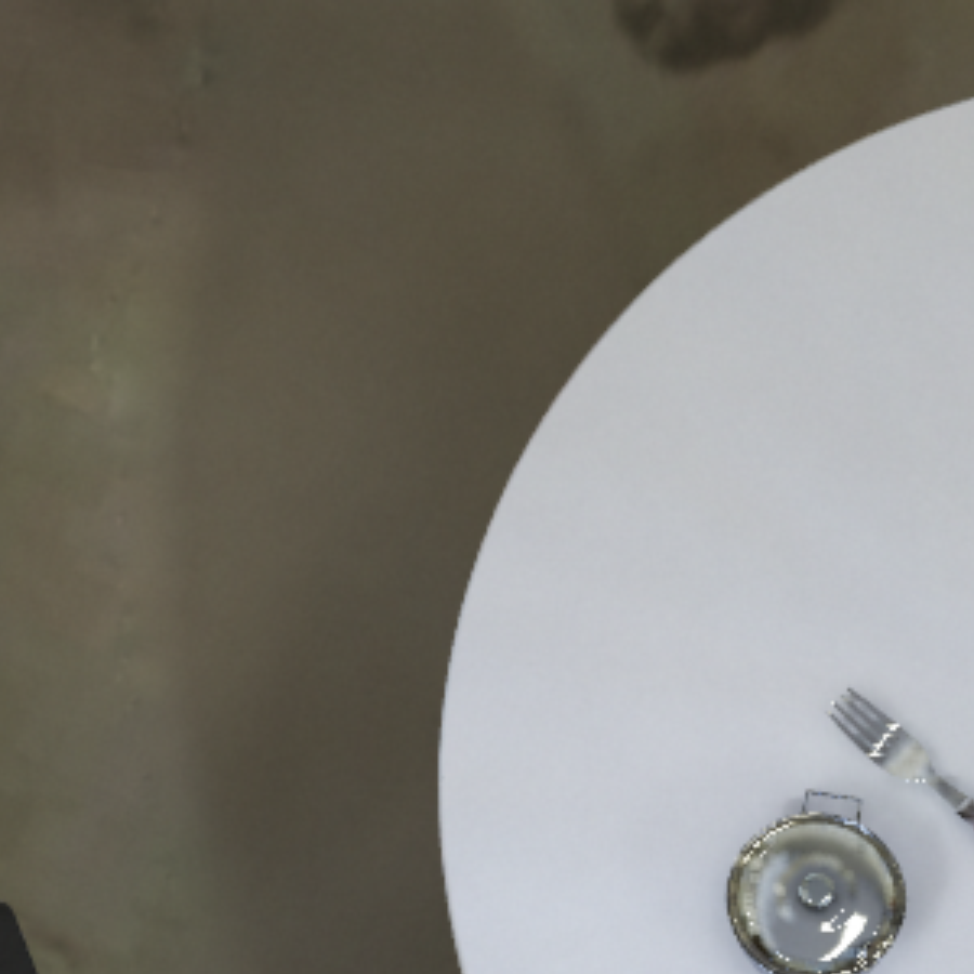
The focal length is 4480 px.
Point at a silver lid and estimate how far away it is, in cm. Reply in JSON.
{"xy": [829, 900], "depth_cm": 246.2}
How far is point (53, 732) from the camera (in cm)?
332.6
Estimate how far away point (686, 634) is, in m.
2.57
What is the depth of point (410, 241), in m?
3.47
